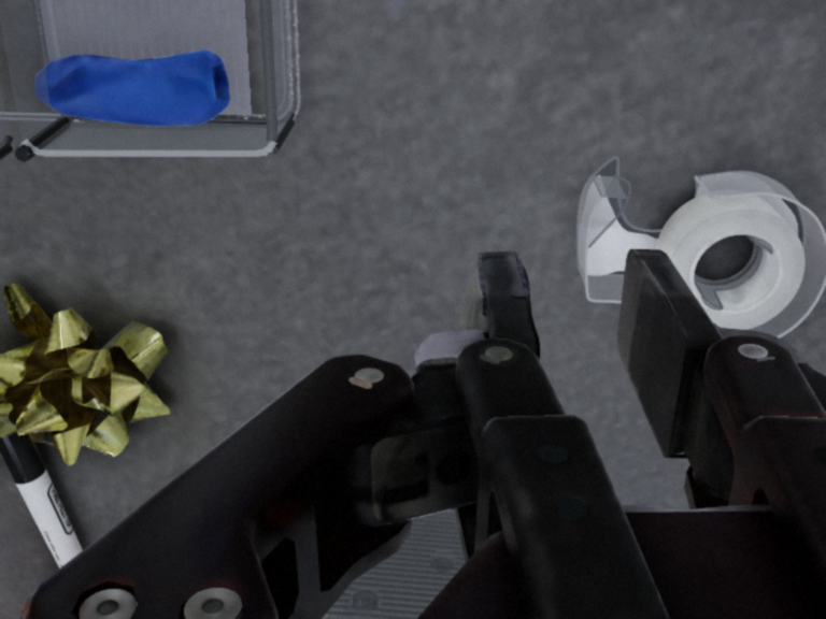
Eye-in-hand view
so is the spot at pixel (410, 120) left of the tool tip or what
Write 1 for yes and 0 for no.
1
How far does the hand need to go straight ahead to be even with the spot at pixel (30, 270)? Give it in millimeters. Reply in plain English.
The gripper's remaining advance to be level with the spot at pixel (30, 270) is 138 millimeters.
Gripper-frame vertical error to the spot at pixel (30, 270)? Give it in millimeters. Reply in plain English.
The up/down offset of the spot at pixel (30, 270) from the tool axis, in the tool frame, is 53 millimeters down.
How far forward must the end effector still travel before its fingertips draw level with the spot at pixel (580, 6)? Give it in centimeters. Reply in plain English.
The fingertips would draw level with the spot at pixel (580, 6) after a forward move of 13.2 centimeters.
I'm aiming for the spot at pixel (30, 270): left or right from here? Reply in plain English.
With respect to the fingers, the spot at pixel (30, 270) is located on the left.
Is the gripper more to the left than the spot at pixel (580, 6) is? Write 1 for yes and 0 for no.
1
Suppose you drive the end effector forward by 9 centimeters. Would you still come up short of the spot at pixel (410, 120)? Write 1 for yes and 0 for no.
1
